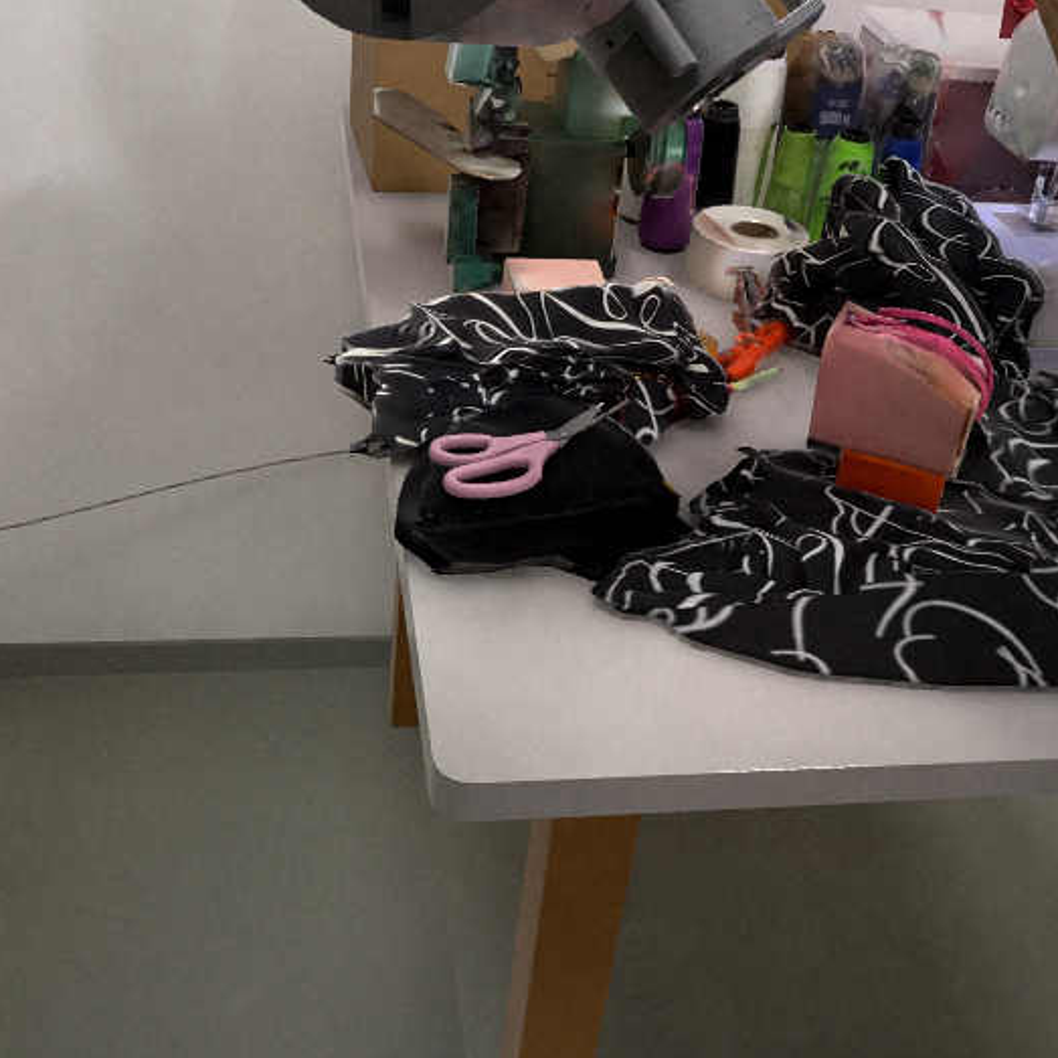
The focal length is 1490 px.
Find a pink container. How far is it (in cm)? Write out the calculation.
Position in the image: (876, 375)
Opposite edges: (819, 362), (985, 408)
Apparent size = sqrt((985 - 819)**2 + (408 - 362)**2) = 172 px
True size ~ 10.7 cm
Distance from the camera = focal length * true size / apparent size = 1490 * 10.7 / 172 = 92.7 cm
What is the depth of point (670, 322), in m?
1.114
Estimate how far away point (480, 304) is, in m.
1.078
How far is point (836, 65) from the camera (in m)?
1.332
